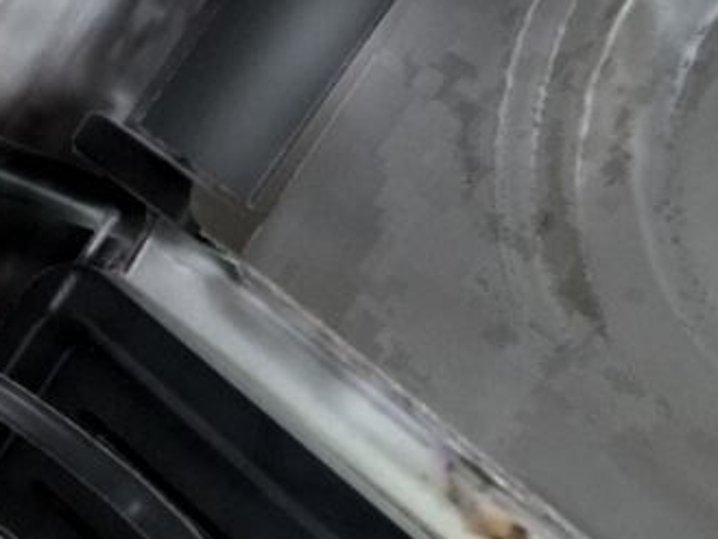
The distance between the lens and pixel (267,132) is 467 millimetres.
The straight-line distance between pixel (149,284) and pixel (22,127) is 58 millimetres.
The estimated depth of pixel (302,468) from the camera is 484 millimetres.
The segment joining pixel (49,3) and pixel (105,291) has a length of 82 millimetres.
